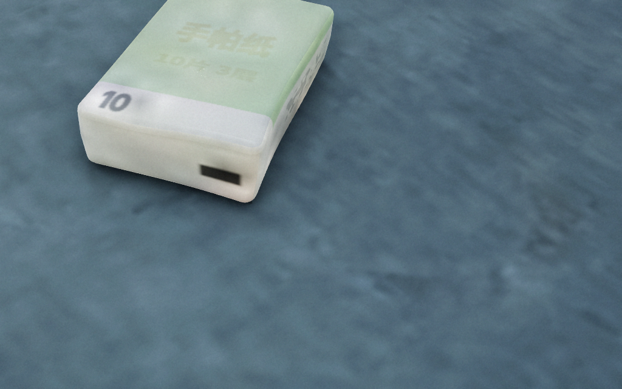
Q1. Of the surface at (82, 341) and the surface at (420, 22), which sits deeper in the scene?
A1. the surface at (420, 22)

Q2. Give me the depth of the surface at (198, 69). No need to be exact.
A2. 22 cm

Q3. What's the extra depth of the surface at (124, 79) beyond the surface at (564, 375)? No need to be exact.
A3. 3 cm

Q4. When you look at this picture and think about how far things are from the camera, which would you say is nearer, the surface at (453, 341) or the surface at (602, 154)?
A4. the surface at (453, 341)

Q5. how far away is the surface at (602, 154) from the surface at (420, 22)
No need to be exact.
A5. 8 cm

